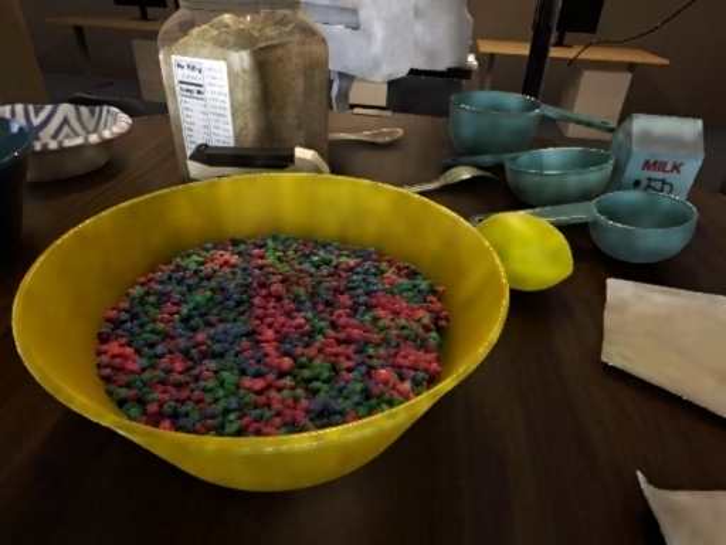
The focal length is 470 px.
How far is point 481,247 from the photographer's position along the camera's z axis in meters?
0.20

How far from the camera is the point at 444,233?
222 millimetres

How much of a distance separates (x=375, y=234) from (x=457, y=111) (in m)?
0.26

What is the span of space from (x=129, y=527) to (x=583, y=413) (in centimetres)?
18.4

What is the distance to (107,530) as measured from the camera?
0.16 metres

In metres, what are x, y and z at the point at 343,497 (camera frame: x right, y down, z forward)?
(-0.007, 0.081, 0.169)

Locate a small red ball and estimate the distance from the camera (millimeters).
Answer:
(346, 361), 180 millimeters

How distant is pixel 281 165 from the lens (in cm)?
29.0

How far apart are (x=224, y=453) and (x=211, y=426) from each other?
0.136ft

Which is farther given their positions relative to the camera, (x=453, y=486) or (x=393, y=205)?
(x=393, y=205)

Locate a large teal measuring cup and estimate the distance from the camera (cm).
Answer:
(499,118), 43.5 cm

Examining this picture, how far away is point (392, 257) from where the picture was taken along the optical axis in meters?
0.24

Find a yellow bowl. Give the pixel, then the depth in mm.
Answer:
(375, 212), 249 mm

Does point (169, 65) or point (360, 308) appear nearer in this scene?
point (360, 308)

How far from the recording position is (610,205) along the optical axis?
13.43 inches

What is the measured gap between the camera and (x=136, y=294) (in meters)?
0.20

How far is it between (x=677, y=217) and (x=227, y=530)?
334 millimetres

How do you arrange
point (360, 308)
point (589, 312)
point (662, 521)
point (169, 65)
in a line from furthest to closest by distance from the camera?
point (169, 65) → point (589, 312) → point (360, 308) → point (662, 521)

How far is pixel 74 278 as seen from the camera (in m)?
0.18

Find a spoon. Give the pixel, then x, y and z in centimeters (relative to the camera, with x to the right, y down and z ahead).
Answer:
[380, 135], at (2.0, -15.5, 53.0)

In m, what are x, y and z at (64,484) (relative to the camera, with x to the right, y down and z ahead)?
(-0.108, 0.076, 0.169)
